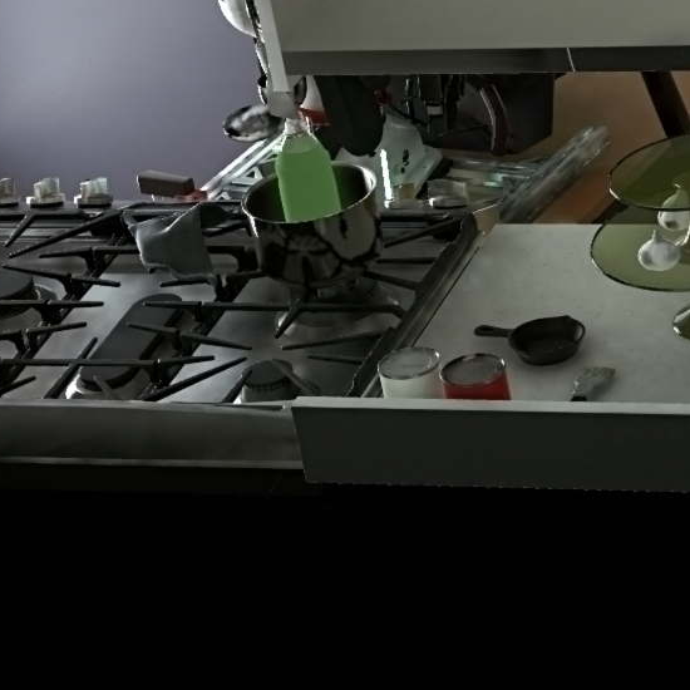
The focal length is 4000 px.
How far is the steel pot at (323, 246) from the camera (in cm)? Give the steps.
Actual size: about 16.0 cm
Opposite edges: (253, 239), (379, 214)
Size in the image = sqrt((379 - 253)^2 + (239 - 214)^2) = 128 px
Distance from the camera = focal length * actual size / size in the image = 4000 * 16.0 / 128 = 500.0 cm
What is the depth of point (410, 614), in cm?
471.4
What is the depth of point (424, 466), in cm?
460.1
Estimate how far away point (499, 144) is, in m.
5.53
